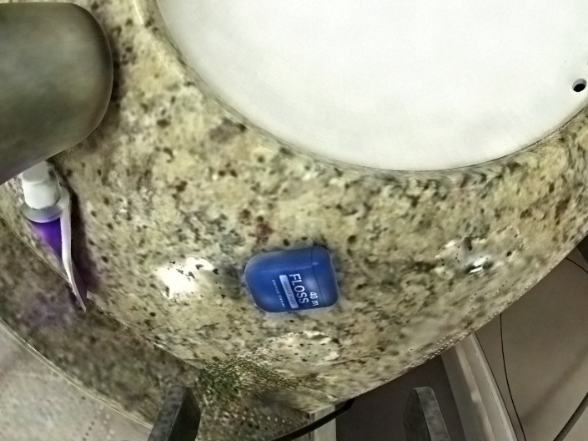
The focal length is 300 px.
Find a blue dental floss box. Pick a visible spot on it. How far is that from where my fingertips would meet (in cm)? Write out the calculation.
Where the fingertips would meet: at (301, 390), depth ≈ 9.2 cm
Blue dental floss box: at (288, 280), depth ≈ 16.3 cm
Ahead = object depth − fingertip depth = 16.3 − 9.2 = 7.1 cm
Right of the fingertips ≈ -0.8 cm
Down from the fingertips ≈ -2.1 cm
Straight-line distance = √(ahead² + right² + down²) = √(7.1² + (-0.8)² + (-2.1)²) = 7.4 cm
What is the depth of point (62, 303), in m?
0.187
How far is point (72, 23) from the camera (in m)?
0.093
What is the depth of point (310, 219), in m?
0.167
